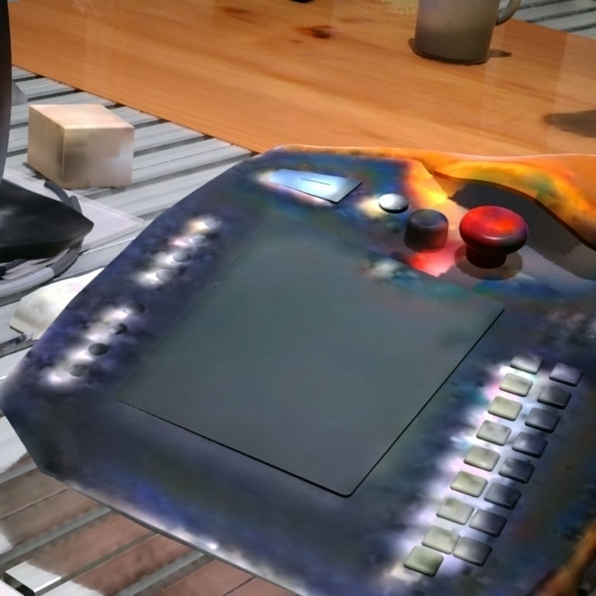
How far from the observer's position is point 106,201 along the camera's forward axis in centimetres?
87.7

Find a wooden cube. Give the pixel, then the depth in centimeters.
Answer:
[86,160], 88.5 centimeters

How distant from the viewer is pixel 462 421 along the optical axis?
541 mm

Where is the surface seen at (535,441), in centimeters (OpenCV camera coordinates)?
(8.9, 5.4, 53.1)

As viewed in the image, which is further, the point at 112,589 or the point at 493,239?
the point at 493,239

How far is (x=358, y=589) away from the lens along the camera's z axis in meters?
0.473

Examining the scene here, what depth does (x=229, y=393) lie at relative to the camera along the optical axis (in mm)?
548

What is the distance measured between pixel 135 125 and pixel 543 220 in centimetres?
45.2

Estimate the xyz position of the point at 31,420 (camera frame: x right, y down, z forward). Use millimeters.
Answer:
(-100, 46, 531)

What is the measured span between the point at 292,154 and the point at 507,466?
0.231 meters

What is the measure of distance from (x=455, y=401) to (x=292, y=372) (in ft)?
0.215

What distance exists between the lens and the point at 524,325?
0.591 meters

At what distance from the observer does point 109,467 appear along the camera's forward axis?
514mm

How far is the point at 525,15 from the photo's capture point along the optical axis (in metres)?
1.553

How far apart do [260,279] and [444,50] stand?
2.418ft

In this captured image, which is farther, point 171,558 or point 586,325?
point 586,325

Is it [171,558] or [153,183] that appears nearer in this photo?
[171,558]

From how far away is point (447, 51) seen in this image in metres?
1.295
